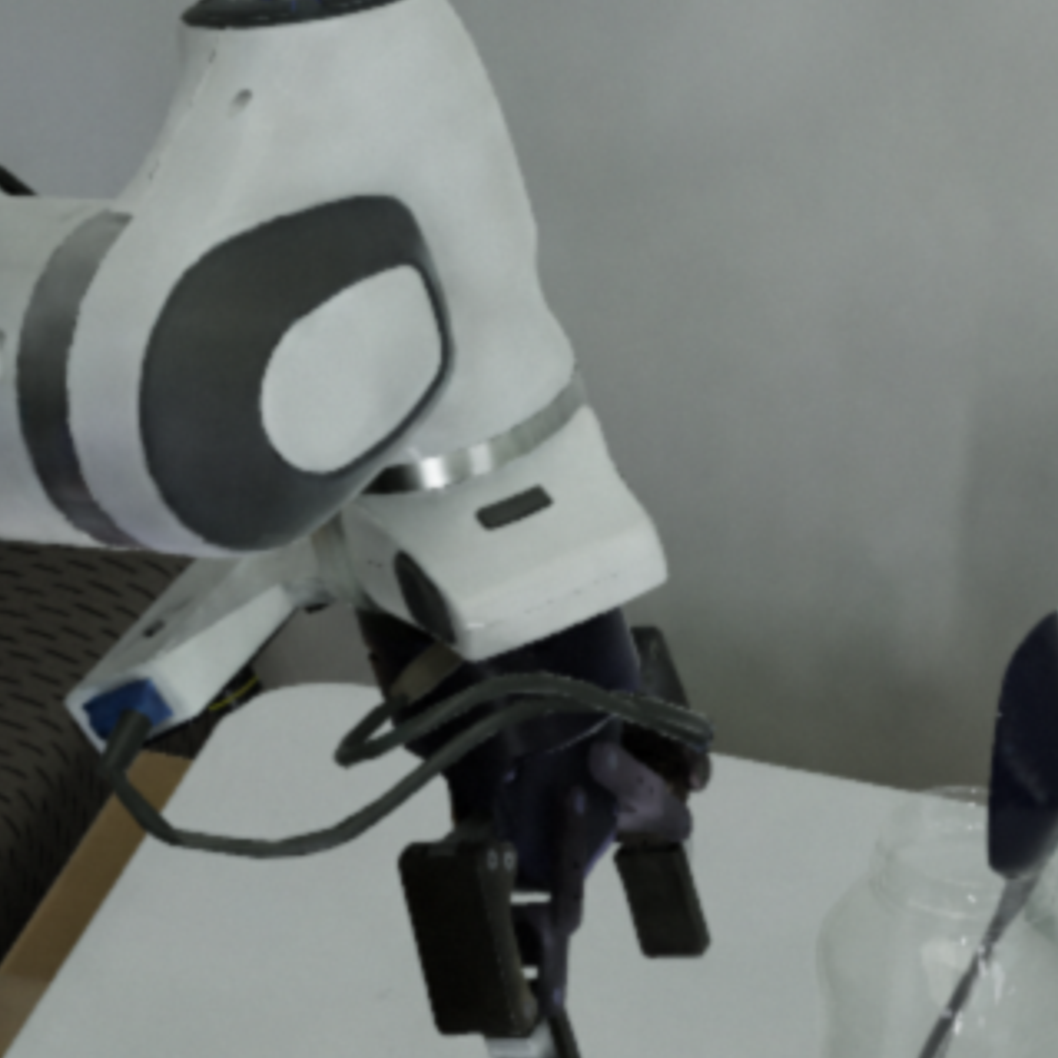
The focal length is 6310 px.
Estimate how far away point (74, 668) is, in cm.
242.6
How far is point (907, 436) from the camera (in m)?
2.462
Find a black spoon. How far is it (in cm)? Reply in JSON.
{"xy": [1046, 714], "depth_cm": 188.9}
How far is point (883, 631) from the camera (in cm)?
251.0
